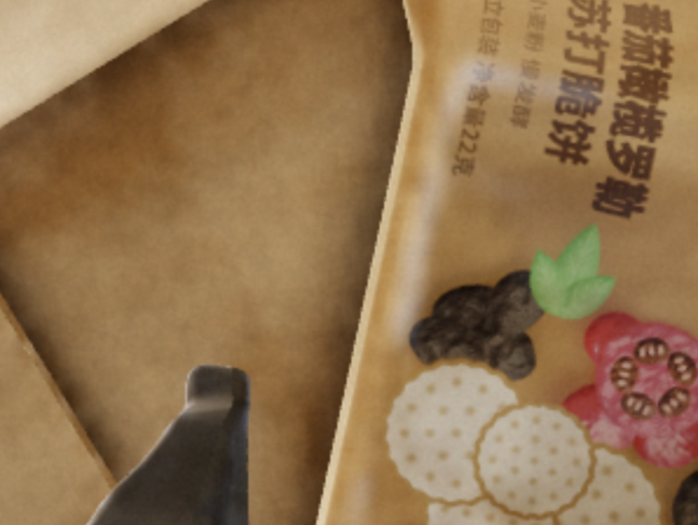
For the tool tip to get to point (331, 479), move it 3 centimetres left, 3 centimetres down and 3 centimetres forward.
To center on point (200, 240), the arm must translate left.
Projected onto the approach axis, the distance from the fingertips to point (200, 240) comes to 5 centimetres.
